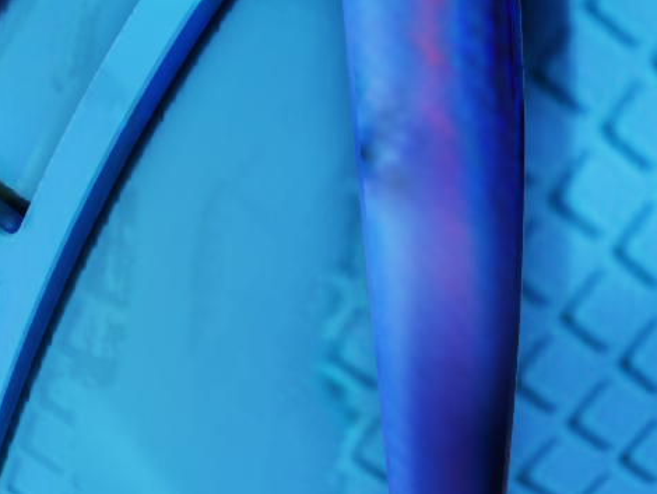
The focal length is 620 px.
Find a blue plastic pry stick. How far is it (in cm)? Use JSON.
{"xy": [441, 253], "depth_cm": 4.1}
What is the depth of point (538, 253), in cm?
5.3
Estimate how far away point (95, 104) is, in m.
0.045
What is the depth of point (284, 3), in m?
0.047
